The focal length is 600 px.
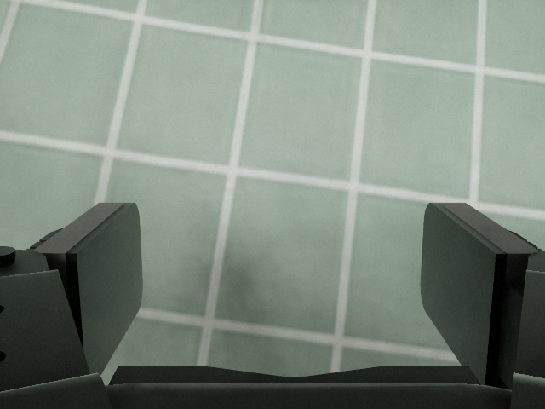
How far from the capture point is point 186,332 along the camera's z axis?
0.177 meters

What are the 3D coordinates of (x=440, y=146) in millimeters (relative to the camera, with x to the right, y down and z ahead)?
(55, -19, 196)

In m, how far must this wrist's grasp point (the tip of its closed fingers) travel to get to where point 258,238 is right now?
0.067

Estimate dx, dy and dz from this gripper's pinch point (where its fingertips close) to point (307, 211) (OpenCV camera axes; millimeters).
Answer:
(9, -8, 69)

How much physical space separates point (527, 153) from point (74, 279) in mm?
162

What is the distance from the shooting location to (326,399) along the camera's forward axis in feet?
0.150

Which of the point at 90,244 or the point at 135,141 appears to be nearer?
the point at 90,244

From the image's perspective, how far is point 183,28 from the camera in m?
0.202

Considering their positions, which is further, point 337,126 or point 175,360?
point 337,126

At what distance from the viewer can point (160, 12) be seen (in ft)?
0.665

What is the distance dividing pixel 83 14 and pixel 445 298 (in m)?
0.154

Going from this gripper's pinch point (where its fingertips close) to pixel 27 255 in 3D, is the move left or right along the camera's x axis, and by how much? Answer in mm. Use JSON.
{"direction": "left", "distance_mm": 34}

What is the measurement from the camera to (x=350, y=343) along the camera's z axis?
17.8 cm

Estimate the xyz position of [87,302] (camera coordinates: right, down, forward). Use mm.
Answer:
(-27, 14, 87)

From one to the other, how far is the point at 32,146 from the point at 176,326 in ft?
0.236

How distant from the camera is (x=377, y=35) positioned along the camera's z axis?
20.6cm

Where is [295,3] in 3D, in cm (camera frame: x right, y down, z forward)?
(0.8, -6.9, 20.7)

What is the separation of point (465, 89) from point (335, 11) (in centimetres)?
5.2

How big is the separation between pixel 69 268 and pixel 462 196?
0.465 ft

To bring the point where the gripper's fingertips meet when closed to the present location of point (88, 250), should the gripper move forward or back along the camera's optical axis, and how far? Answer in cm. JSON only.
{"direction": "back", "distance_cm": 3.1}

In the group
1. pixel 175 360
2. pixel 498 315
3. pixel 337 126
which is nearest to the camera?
pixel 498 315

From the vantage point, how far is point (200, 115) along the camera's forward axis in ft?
0.639

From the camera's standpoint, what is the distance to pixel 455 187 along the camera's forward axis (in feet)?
0.634

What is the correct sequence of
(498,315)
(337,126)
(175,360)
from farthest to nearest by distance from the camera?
(337,126)
(175,360)
(498,315)

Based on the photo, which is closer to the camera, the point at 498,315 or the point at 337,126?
the point at 498,315

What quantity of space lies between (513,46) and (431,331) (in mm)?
103

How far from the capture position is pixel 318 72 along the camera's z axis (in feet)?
0.659
